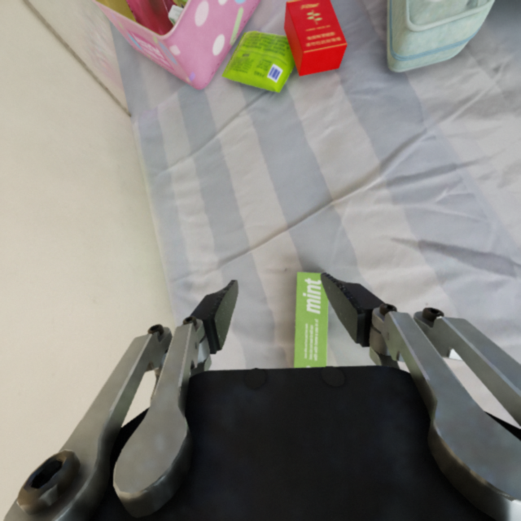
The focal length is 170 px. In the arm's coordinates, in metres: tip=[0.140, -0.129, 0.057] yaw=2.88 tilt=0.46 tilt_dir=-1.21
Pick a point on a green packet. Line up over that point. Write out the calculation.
Green packet: at (273, 58)
Going straight down, the gripper lands at: (293, 277)
Gap right in the picture ≈ 0.005 m, after correcting for the viewing angle (in raw pixels, the point is left of the landing spot)
Gap up in the picture ≈ 0.292 m
Picture right, in the arm's axes = (cos(yaw), sin(yaw)) = (cos(2.88), sin(2.88)) = (-0.966, 0.259)
Picture up, in the arm's axes = (-sin(yaw), cos(yaw)) = (-0.259, -0.966)
Move = gap right × picture right + gap up × picture up = 0.005 × (-0.966, 0.259) + 0.292 × (-0.259, -0.966) = (-0.080, -0.281) m
Target = tip + move = (0.140, -0.129) + (-0.080, -0.281) = (0.060, -0.410) m
Length of the move = √((-0.080)² + (-0.281)²) = 0.292 m
Lined up already (within 0.02 m)? 0.292 ≥ 0.02, so no
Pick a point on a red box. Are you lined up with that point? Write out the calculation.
Red box: at (305, 32)
Going straight down, the gripper lands at: (293, 277)
Gap right in the picture ≈ 0.047 m
Gap up in the picture ≈ 0.281 m
Picture right, in the arm's axes = (cos(yaw), sin(yaw)) = (cos(2.88), sin(2.88)) = (-0.966, 0.259)
Picture up, in the arm's axes = (-sin(yaw), cos(yaw)) = (-0.259, -0.966)
Move = gap right × picture right + gap up × picture up = 0.047 × (-0.966, 0.259) + 0.281 × (-0.259, -0.966) = (-0.118, -0.259) m
Target = tip + move = (0.140, -0.129) + (-0.118, -0.259) = (0.022, -0.388) m
Length of the move = √((-0.118)² + (-0.259)²) = 0.285 m
Lined up (within 0.02 m)? 0.285 ≥ 0.02, so no
